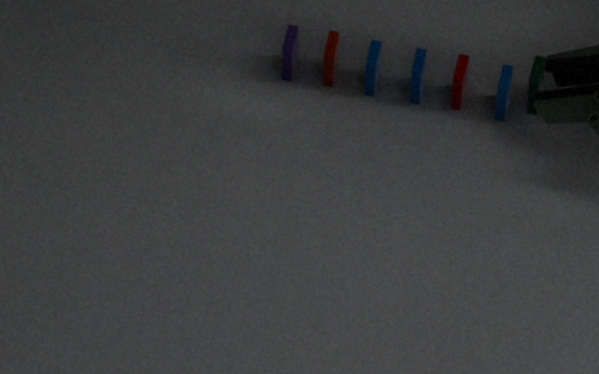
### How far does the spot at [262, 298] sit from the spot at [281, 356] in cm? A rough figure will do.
5 cm

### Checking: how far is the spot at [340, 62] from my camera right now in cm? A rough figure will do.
361 cm

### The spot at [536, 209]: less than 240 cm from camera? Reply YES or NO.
NO

